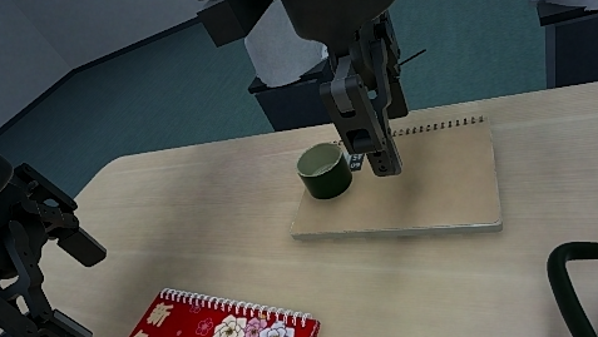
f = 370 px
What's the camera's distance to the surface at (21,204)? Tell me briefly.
256 mm, roughly.

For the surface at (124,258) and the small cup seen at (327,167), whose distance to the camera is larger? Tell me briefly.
The surface at (124,258).

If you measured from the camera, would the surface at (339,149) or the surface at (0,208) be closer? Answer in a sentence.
The surface at (0,208) is the nearer one.

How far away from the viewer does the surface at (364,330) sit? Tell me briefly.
About 315 mm.

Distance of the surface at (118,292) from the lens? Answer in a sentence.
It's about 481 mm away.

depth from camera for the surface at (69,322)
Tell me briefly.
About 249 mm.

